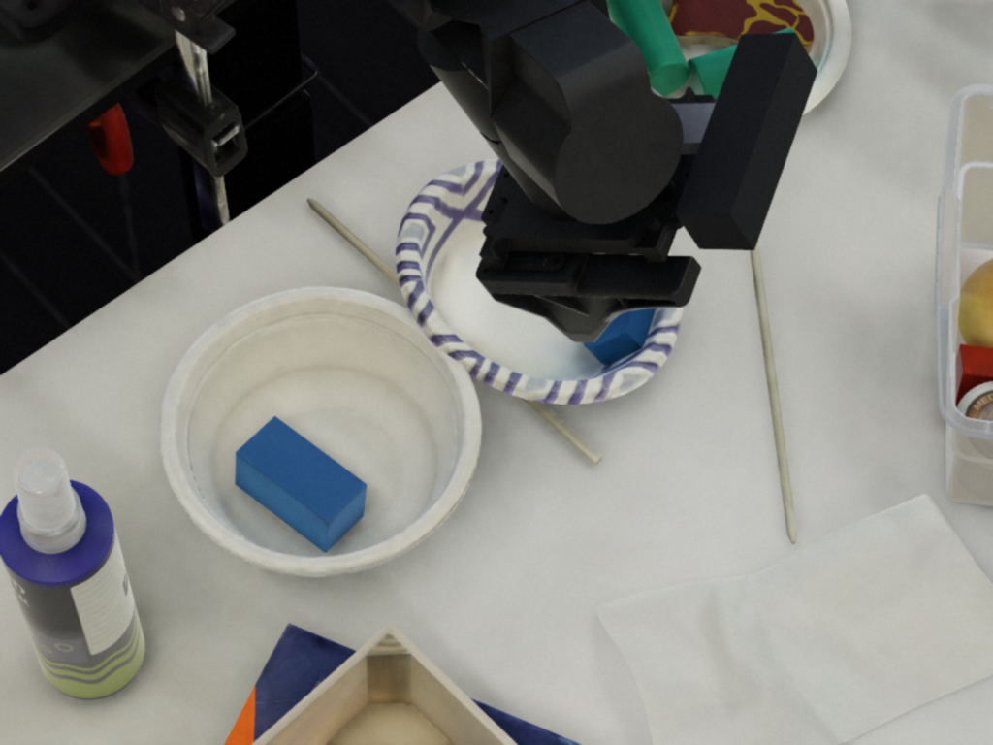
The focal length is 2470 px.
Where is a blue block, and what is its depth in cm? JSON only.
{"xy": [299, 495], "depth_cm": 119.4}
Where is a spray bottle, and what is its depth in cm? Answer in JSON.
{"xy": [60, 608], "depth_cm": 108.4}
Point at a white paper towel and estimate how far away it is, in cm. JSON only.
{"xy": [758, 636], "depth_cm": 119.2}
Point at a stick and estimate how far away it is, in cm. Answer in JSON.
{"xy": [775, 409], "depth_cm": 126.3}
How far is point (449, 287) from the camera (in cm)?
127.3
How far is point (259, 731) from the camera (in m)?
1.127
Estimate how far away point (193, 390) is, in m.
1.206
